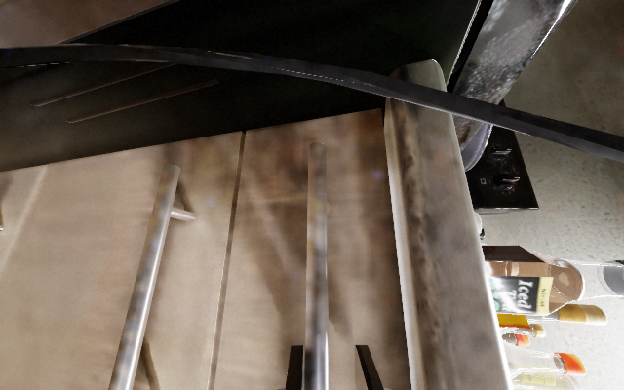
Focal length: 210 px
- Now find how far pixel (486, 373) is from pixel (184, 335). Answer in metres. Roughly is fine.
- Around 0.19m.
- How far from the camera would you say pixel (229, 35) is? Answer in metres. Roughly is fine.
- Maybe 0.13m.
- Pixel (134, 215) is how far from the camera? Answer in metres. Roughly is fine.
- About 0.21m.
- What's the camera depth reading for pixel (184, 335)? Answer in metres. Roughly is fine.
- 0.16m.
